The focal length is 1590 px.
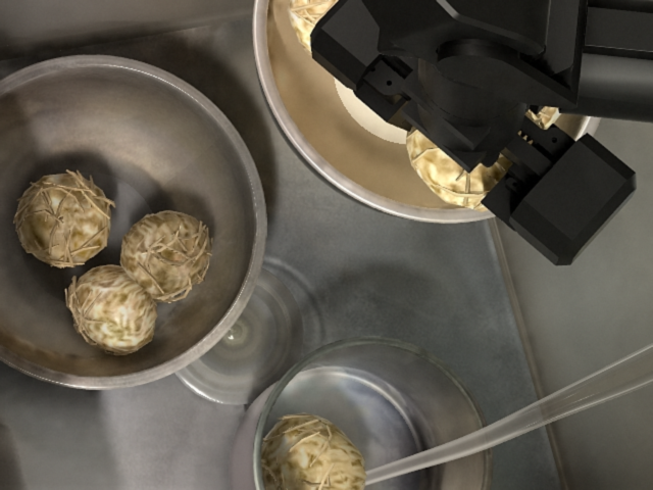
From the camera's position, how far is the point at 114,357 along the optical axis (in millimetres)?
1152

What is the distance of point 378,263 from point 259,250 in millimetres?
139

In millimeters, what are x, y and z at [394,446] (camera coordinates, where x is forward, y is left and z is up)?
(1214, -52, -154)

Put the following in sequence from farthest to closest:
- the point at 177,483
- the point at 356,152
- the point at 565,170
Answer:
the point at 177,483 → the point at 356,152 → the point at 565,170

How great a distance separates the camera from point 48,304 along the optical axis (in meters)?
1.166

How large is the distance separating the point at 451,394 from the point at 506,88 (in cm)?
45.3

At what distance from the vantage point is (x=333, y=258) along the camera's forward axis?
123.6cm

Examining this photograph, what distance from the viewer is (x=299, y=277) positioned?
1.228 metres

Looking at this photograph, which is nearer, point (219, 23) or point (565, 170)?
point (565, 170)

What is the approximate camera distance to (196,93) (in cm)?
114.7

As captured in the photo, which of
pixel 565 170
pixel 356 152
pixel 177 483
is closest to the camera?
pixel 565 170

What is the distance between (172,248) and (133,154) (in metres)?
0.110

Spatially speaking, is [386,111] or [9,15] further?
[9,15]

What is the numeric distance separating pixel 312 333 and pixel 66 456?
20.8 cm

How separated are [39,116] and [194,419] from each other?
0.252 m

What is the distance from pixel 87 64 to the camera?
3.718ft

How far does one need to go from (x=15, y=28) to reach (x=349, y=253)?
305mm

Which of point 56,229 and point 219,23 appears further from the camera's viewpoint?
point 219,23

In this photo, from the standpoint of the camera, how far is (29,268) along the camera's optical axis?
1169 millimetres

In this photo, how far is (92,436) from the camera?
1.166m

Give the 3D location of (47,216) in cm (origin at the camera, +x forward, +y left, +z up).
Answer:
(112.0, 19.6, 2.0)

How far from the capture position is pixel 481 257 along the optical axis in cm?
126.1

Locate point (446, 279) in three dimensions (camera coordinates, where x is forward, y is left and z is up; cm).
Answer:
(125.2, -9.4, -2.7)
